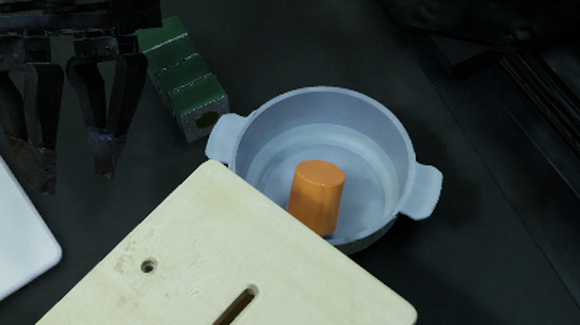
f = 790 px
Estimate how far the spot at pixel x=131, y=51 lies from the green block seen at x=192, y=68 in the physical scene. Answer: Around 3.7 inches.
If you measured from the camera, would the spot at pixel x=281, y=7 or the spot at pixel x=86, y=228 be closer? Answer: That would be the spot at pixel x=86, y=228.
Give the depth of the green block seen at x=192, y=68 relative to the camera. Answer: Approximately 22.8 inches.
Which is nearest the camera out of the spot at pixel x=313, y=52 and the spot at pixel x=266, y=208? Answer: Pretty sure it's the spot at pixel x=266, y=208.
Compute the norm of the vector from the spot at pixel x=281, y=7 to the spot at pixel x=266, y=208. Answer: It's about 10.6 inches.
Between the spot at pixel x=144, y=182 and the spot at pixel x=313, y=52, how far is it? Answer: 6.7 inches
